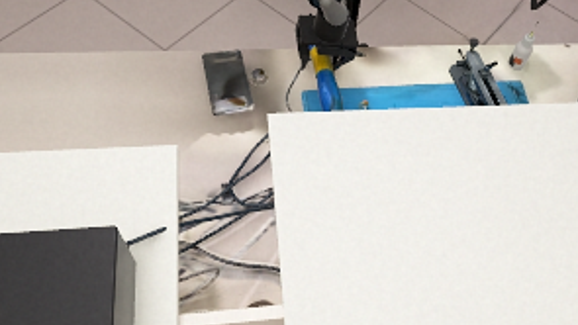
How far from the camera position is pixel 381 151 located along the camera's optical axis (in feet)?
2.647

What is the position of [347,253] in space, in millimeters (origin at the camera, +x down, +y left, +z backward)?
(113, -73, -727)

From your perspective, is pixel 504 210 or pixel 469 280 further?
pixel 504 210

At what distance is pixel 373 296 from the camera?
0.698 m

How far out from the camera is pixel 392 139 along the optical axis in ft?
2.682

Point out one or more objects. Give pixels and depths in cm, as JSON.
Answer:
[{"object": "dark grey phone", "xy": [238, 98], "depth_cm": 112.3}, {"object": "grey clamp holder", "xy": [473, 65], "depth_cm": 113.4}, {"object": "black box", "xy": [4, 300], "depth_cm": 59.6}]

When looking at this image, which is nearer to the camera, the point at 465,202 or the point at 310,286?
the point at 310,286

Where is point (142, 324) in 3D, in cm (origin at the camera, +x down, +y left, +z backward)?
(18.1, 16.2, -68.0)

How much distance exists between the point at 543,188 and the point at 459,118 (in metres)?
0.156

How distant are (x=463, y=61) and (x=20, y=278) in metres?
0.889

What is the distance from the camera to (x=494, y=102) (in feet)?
3.683

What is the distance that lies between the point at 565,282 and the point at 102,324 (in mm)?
540

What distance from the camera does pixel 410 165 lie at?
0.796m

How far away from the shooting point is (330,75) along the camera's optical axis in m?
1.116

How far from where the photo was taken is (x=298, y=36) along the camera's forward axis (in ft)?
3.541

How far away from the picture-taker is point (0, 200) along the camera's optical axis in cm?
75.8

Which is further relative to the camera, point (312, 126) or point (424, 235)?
point (312, 126)
